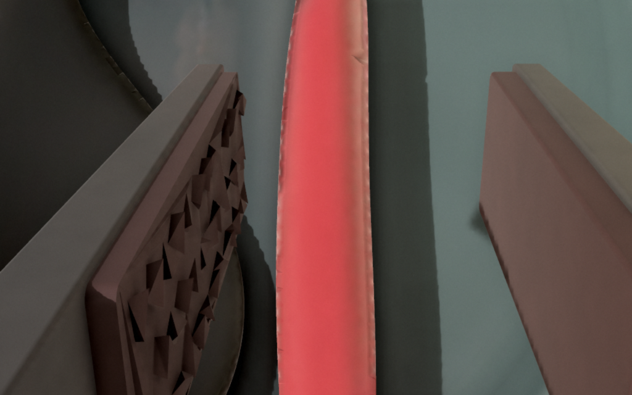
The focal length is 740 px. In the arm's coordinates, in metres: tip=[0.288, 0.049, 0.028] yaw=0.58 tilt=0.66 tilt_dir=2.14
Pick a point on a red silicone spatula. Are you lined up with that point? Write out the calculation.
Red silicone spatula: at (333, 44)
Where the gripper would land if lowered vertically: (358, 212)
Gap right in the image ≈ -0.006 m
Gap up in the image ≈ 0.034 m
Image right, in the arm's axes = (cos(yaw), sin(yaw)) = (cos(0.58), sin(0.58)) = (0.836, 0.548)
Image up, in the arm's axes = (-sin(yaw), cos(yaw)) = (-0.548, 0.836)
Move = gap right * image right + gap up * image up = -0.006 * (0.836, 0.548) + 0.034 * (-0.548, 0.836) = (-0.024, 0.025) m
New position = tip + move = (0.288, 0.049) + (-0.024, 0.025) = (0.264, 0.074) m
Distance to move = sqrt((-0.024)^2 + 0.025^2) = 0.035 m
Lined up (within 0.02 m)? 0.035 >= 0.02, so no
